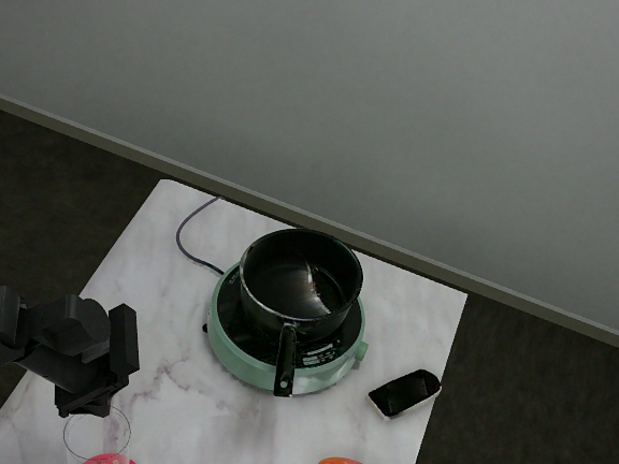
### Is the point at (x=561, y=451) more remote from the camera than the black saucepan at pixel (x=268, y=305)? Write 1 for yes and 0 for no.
1

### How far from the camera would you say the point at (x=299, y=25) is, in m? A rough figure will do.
2.3 m.

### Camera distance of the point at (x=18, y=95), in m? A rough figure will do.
2.8 m.

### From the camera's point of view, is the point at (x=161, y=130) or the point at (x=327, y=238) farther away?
The point at (x=161, y=130).

